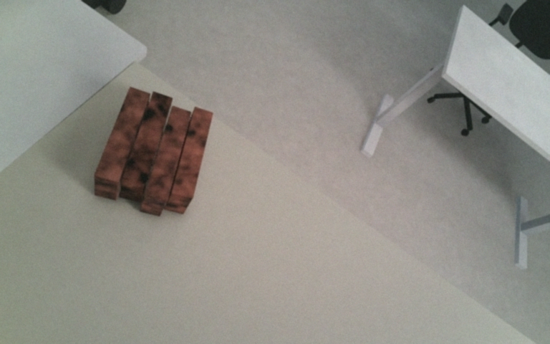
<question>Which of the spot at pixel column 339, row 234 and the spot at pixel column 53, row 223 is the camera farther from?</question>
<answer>the spot at pixel column 339, row 234</answer>
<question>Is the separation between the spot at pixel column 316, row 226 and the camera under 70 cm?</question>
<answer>nope</answer>
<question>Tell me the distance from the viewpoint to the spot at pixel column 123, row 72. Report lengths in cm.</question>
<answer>around 92.9 cm</answer>
